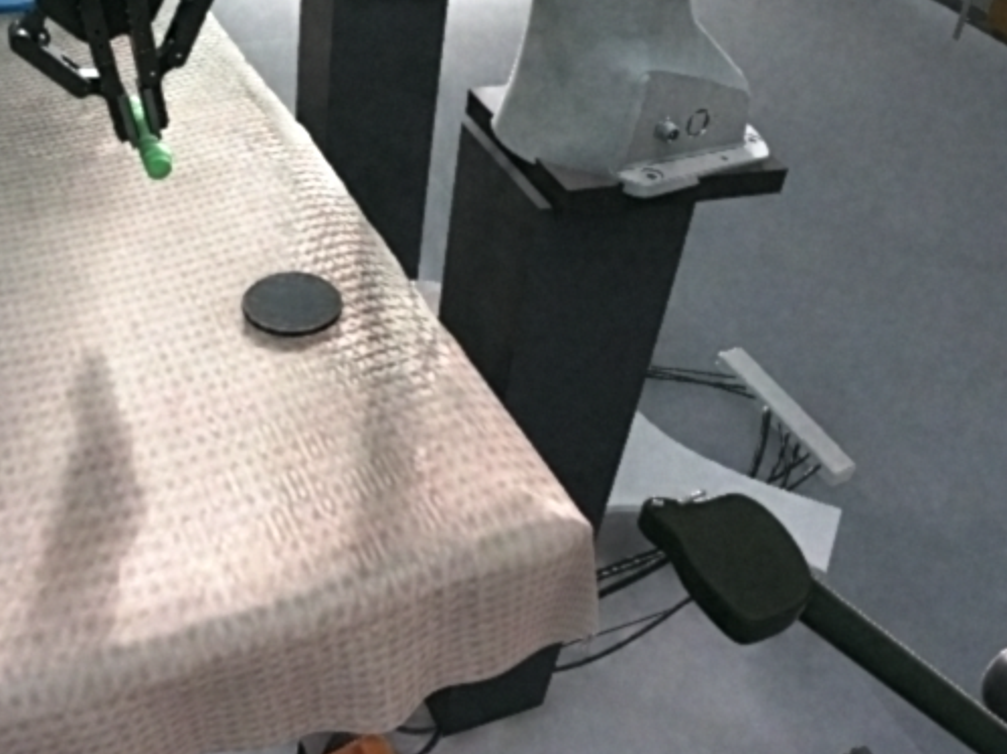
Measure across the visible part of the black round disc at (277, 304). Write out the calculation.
True size ≈ 5.9 cm
Edge pixels: (240, 304), (343, 304)
Apparent size = 343 - 240 = 103 px
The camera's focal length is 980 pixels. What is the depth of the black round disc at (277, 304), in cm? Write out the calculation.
Distance from the camera = focal length × true size / apparent size = 980 × 5.9 / 103 = 56.1 cm
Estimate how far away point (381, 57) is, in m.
1.101
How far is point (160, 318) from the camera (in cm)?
53.1
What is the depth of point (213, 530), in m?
0.420
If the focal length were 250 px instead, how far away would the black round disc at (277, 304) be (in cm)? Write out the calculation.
Distance from the camera = focal length × true size / apparent size = 250 × 5.9 / 103 = 14.3 cm
